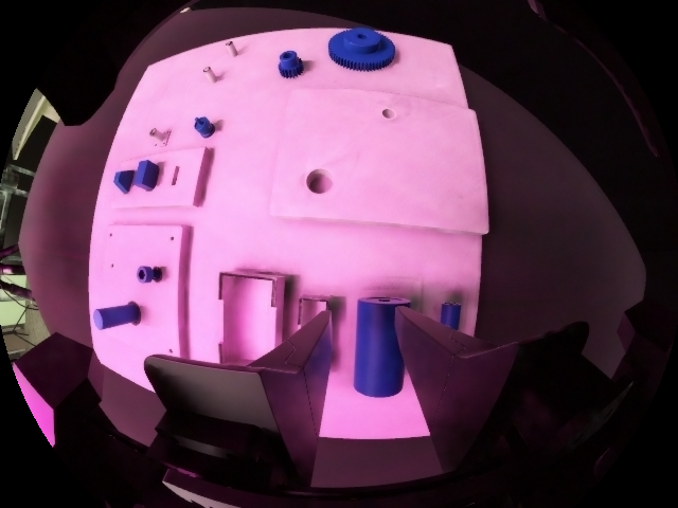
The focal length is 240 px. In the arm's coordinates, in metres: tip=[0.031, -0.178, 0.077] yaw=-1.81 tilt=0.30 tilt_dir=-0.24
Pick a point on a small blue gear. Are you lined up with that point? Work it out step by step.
Small blue gear: pixel (288, 64)
Where the gripper would land: (359, 309)
Gap right in the image: about -0.045 m
Gap up in the image: about 0.193 m
Image right, in the arm's axes = (cos(yaw), sin(yaw)) = (cos(-1.81), sin(-1.81)) = (-0.237, -0.972)
Image up, in the arm's axes = (-sin(yaw), cos(yaw)) = (0.972, -0.237)
Move = gap right * image right + gap up * image up = -0.045 * (-0.237, -0.972) + 0.193 * (0.972, -0.237) = (0.198, -0.002) m
New position = tip + move = (0.031, -0.178) + (0.198, -0.002) = (0.229, -0.180) m
Distance to move = sqrt(0.198^2 + (-0.002)^2) = 0.198 m
Lined up (within 0.02 m)? 0.198 >= 0.02, so no
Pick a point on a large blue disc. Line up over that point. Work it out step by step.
Large blue disc: pixel (375, 49)
Where the gripper would land: (359, 309)
Gap right in the image: about 0.030 m
Gap up in the image: about 0.212 m
Image right, in the arm's axes = (cos(yaw), sin(yaw)) = (cos(-1.81), sin(-1.81)) = (-0.237, -0.972)
Image up, in the arm's axes = (-sin(yaw), cos(yaw)) = (0.972, -0.237)
Move = gap right * image right + gap up * image up = 0.030 * (-0.237, -0.972) + 0.212 * (0.972, -0.237) = (0.199, -0.079) m
New position = tip + move = (0.031, -0.178) + (0.199, -0.079) = (0.230, -0.257) m
Distance to move = sqrt(0.199^2 + (-0.079)^2) = 0.214 m
Lined up before moving (within 0.02 m)? 0.214 >= 0.02, so no
